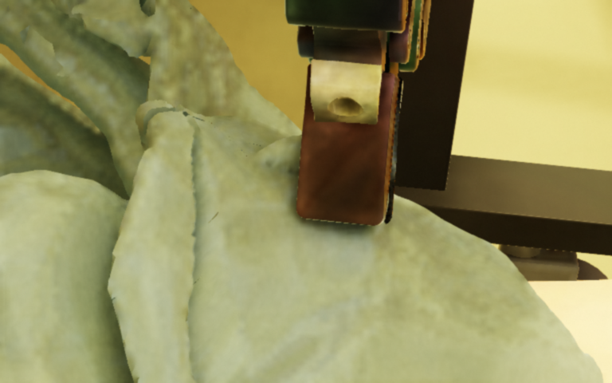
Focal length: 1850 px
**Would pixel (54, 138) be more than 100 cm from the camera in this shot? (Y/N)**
N

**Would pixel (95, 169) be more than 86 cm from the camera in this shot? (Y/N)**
N

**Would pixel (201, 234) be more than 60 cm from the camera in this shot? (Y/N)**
N

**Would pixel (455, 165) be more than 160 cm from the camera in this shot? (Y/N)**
N

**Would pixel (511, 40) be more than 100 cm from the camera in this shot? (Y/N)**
Y

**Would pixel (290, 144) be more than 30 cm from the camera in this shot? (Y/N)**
Y

